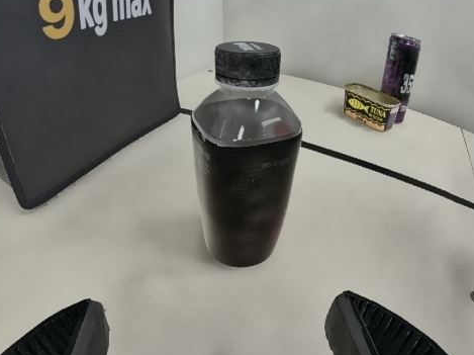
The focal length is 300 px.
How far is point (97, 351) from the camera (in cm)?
10.1
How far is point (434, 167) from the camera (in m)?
0.361
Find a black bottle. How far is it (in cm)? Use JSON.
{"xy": [261, 153], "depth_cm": 17.2}
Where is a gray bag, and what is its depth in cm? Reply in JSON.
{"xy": [43, 4], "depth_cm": 20.7}
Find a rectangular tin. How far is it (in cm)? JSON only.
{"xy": [369, 114], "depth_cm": 43.8}
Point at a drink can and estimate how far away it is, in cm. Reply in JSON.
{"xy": [403, 72], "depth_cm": 40.3}
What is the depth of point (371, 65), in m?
0.542
